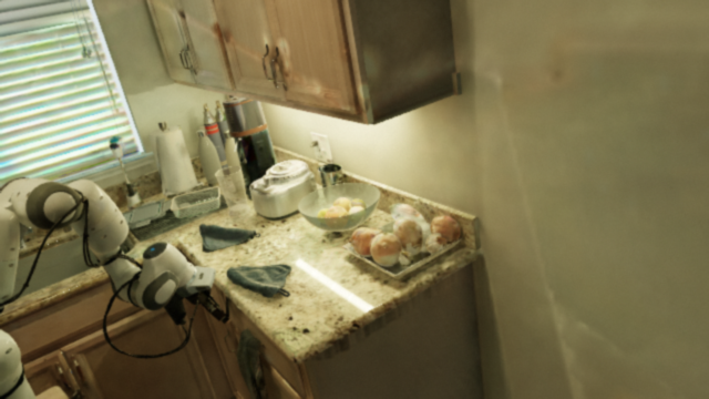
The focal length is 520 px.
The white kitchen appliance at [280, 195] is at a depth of 193 cm.
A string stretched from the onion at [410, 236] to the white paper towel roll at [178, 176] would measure 132 cm.
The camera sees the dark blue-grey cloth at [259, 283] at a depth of 157 cm.
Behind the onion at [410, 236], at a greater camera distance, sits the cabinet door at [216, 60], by 36 cm.
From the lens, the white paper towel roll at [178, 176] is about 239 cm away.
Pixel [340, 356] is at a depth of 141 cm.
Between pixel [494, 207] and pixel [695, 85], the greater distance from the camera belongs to pixel [494, 207].
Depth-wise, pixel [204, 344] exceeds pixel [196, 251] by 31 cm.
